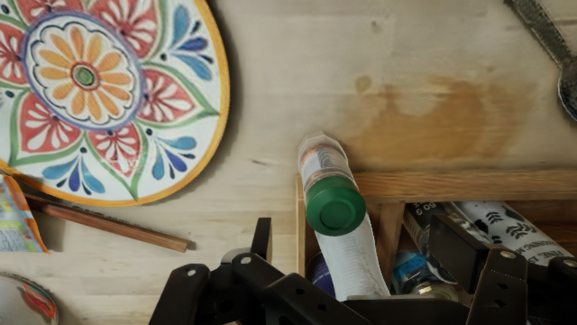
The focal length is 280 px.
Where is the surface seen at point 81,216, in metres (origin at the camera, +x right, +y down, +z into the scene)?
(-0.228, 0.059, 0.312)

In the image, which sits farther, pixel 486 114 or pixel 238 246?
pixel 238 246

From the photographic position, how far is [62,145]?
282mm

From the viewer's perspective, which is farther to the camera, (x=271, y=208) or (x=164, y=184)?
(x=271, y=208)

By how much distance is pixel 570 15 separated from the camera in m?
0.245

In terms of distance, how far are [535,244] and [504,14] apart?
0.193 metres

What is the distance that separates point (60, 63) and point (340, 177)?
0.264 metres

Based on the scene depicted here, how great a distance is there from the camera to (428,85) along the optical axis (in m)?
0.269

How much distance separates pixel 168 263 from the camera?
35.8cm

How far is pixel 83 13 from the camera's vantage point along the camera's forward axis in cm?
23.5

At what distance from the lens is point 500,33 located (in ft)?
0.821

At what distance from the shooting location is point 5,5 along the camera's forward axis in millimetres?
231

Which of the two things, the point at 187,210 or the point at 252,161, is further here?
the point at 187,210

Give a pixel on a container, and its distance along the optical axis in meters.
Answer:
(327, 157), 0.227 meters

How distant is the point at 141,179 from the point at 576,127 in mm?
449

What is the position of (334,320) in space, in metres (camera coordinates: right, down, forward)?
(0.012, 0.041, 0.073)

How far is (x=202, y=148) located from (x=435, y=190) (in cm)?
22.7

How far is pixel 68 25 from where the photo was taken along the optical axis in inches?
9.38

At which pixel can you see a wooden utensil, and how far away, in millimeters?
(181, 245), 331 millimeters
